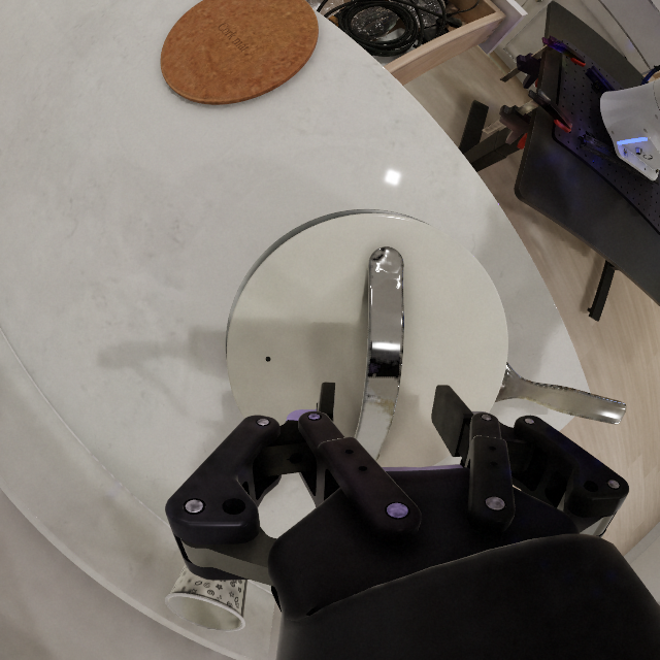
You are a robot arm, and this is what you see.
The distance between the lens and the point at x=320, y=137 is 28 centimetres.
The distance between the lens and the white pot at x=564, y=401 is 23 centimetres.
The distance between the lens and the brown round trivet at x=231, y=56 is 24 centimetres.
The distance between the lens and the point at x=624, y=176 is 44 centimetres.
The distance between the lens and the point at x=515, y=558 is 3 centimetres.
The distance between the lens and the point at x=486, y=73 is 101 centimetres.
